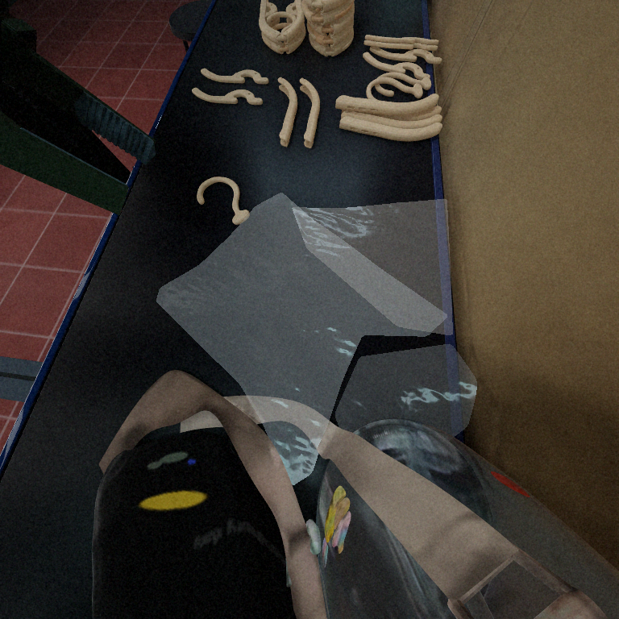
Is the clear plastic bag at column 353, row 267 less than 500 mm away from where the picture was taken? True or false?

True

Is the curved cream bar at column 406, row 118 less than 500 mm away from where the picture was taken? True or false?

True

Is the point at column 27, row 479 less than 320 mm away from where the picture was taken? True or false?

True

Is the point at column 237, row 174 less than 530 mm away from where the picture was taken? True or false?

True

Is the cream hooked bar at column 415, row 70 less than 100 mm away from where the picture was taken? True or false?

False

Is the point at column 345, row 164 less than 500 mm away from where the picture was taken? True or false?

True

